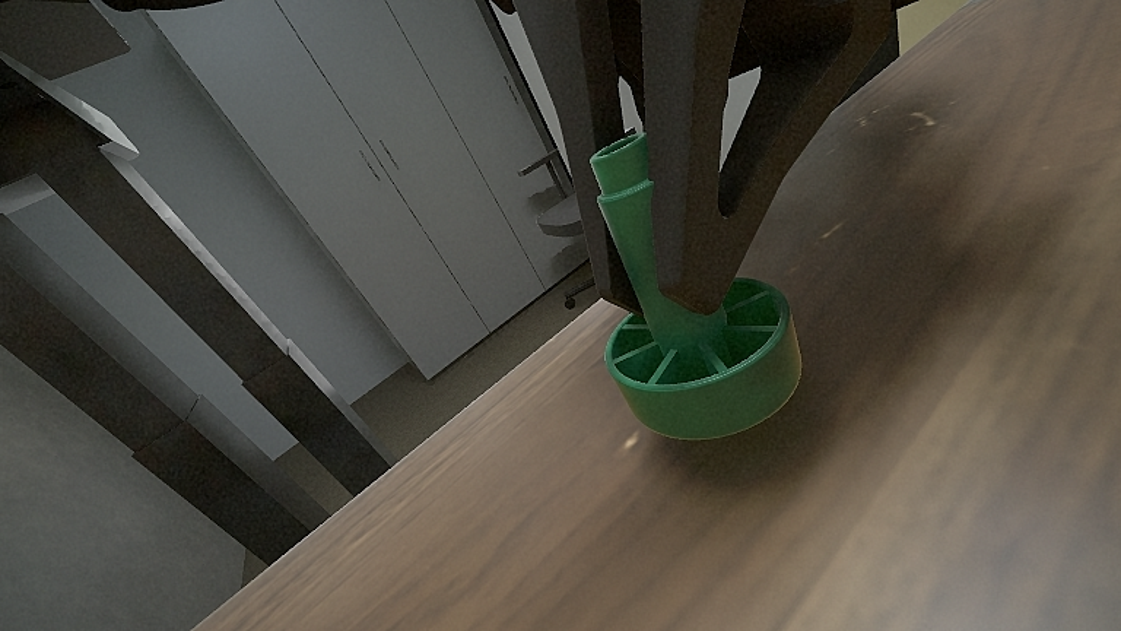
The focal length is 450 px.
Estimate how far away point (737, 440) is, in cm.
8.9
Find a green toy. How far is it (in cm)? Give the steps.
Location: (673, 393)
Opposite edges: (594, 154), (750, 427)
Size in pixels = √((750 − 594)² + (427 − 154)²) = 314 px
Physical size ≈ 4.9 cm
Distance from the camera = focal length × physical size ÷ size in pixels = 450 × 4.9 ÷ 314 = 7.0 cm
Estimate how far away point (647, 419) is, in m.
0.080
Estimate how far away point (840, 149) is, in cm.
18.3
